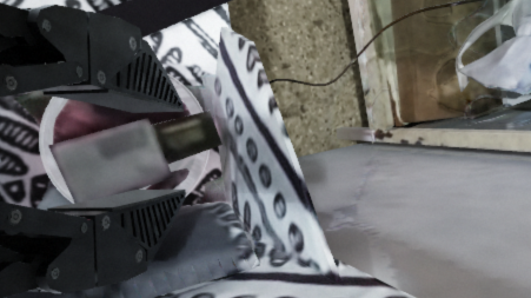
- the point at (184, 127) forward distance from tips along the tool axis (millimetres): 28
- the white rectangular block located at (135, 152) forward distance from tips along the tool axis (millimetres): 14
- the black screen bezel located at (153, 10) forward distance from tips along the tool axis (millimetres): 29
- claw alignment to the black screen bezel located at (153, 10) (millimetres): left 17, up 84
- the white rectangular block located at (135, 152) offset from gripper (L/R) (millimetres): left 20
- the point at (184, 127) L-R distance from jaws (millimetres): right 2
